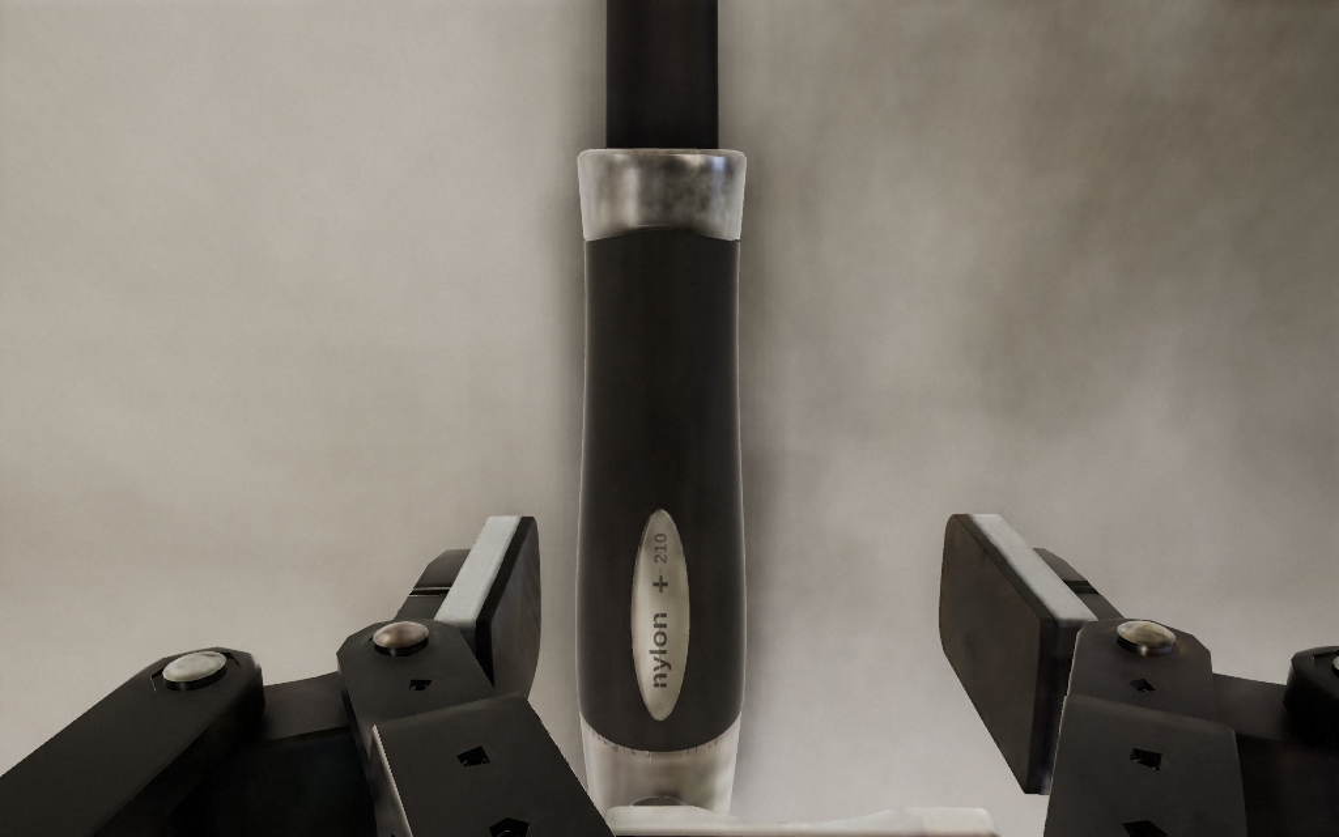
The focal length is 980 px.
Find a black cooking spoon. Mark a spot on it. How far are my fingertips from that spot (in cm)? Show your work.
Where the fingertips would meet: pixel (735, 570), depth ≈ 15.0 cm
Black cooking spoon: pixel (676, 395), depth ≈ 14.4 cm
Ahead = object depth − fingertip depth = 14.4 − 15.0 = -0.6 cm
Right of the fingertips ≈ -0.9 cm
Down from the fingertips ≈ -2.6 cm
Distance = √(ahead² + right² + down²) = √((-0.6)² + (-0.9)² + (-2.6)²) = 2.8 cm
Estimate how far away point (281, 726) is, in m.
0.093
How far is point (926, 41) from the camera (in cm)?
16.1
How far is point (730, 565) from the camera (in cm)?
15.7
